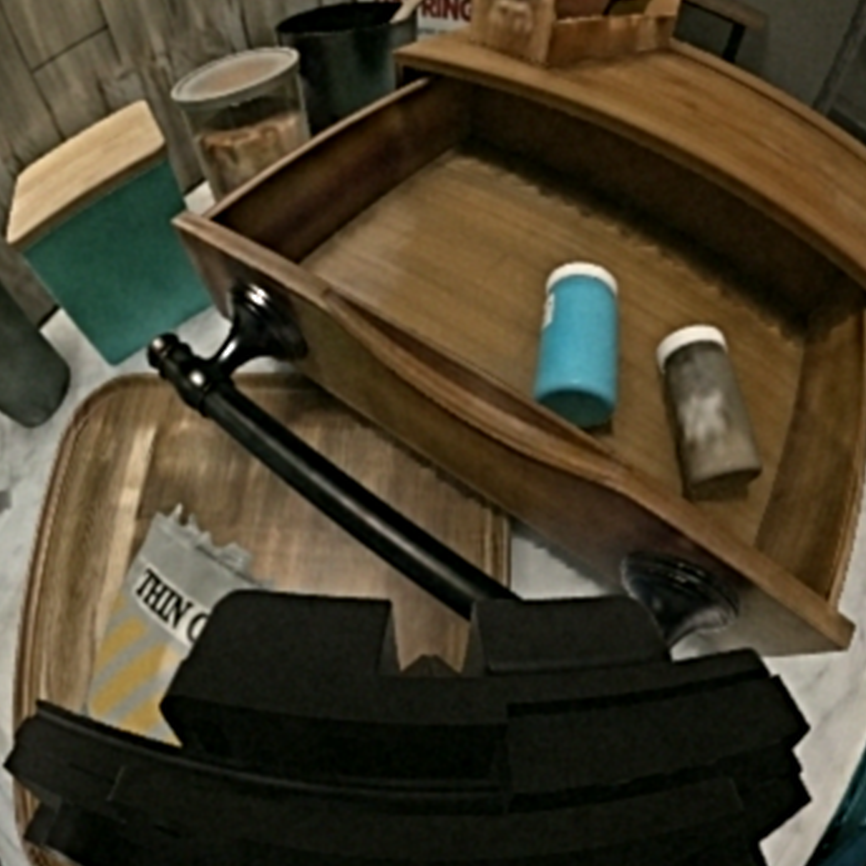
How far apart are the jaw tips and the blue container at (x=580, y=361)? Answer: 14.9 cm
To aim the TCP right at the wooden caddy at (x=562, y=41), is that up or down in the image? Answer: Up
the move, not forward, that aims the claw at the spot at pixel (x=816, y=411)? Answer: 22.8 cm right, 5.9 cm up
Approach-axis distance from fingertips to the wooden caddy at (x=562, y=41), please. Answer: 21.8 cm
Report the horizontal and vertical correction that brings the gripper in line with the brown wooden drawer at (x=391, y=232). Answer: 2.9 cm left, 13.9 cm up
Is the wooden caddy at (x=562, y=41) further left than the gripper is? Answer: No
